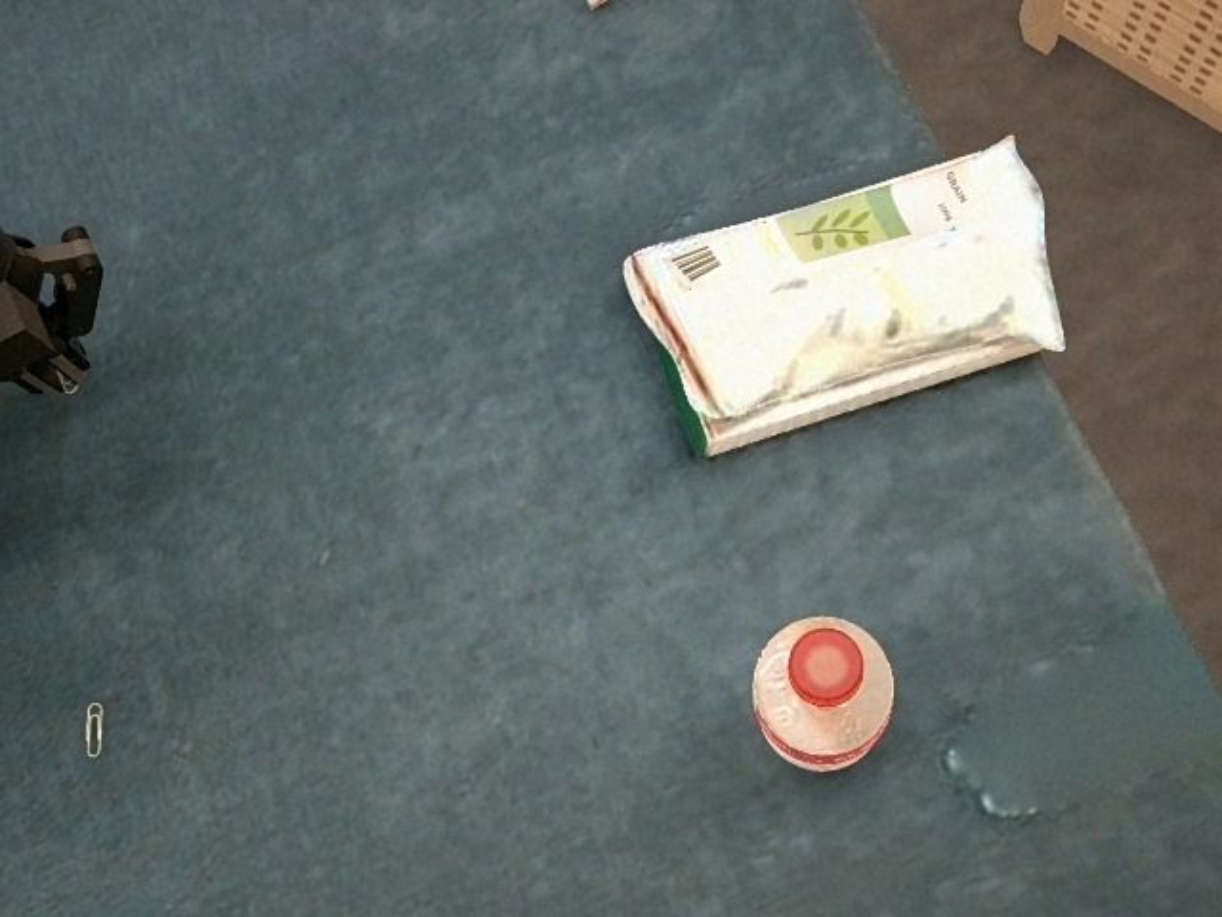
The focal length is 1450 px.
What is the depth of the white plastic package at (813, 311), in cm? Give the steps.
True size ≈ 19.8 cm
Edge pixels: (672, 355), (1044, 240)
Size in pixels = √((1044 − 672)² + (355 − 240)²) = 389 px
Distance from the camera = focal length × true size ÷ size in pixels = 1450 × 19.8 ÷ 389 = 73.8 cm
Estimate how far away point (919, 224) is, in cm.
75.0
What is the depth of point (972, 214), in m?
0.746
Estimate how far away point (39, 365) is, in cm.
76.0
